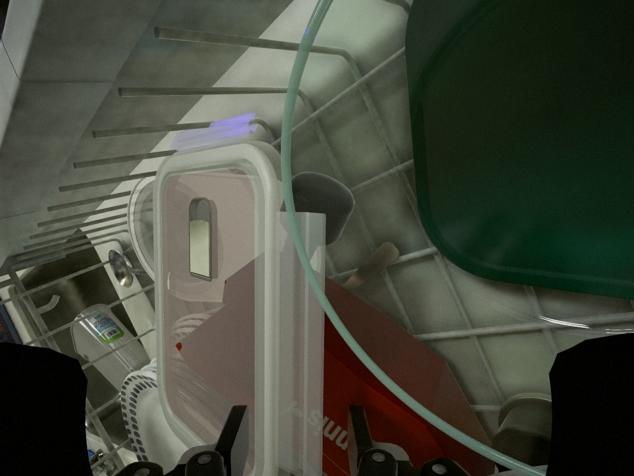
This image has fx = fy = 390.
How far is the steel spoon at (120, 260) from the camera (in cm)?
42.2
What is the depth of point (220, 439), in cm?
14.3
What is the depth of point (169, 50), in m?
0.158
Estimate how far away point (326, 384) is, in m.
0.188
